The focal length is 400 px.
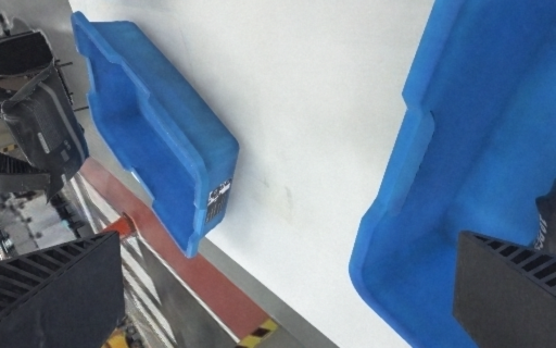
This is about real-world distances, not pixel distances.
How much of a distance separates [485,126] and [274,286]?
44.0 cm

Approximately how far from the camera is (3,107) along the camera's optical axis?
0.343 m

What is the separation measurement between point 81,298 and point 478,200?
25.7 centimetres

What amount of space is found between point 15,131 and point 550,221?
41.3 centimetres

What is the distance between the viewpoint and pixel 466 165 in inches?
10.20

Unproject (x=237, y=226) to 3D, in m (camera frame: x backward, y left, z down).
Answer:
(-0.618, 0.063, 0.081)

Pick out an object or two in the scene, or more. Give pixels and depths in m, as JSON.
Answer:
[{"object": "blue bin", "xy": [184, 197], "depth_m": 0.650}]

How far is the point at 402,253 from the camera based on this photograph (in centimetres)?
29.4

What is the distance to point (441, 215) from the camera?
0.294 meters

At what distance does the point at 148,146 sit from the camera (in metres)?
0.692

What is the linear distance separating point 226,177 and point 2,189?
238 millimetres

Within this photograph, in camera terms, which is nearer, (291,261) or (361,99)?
(361,99)

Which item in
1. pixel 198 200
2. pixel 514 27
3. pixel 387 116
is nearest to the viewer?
pixel 514 27

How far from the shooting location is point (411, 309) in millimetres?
277

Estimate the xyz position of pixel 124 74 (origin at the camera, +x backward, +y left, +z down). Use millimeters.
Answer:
(-652, 249, -161)

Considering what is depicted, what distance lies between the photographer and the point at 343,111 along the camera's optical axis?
33.8cm

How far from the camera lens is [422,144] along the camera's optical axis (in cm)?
20.6

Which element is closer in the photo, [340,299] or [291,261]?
[340,299]
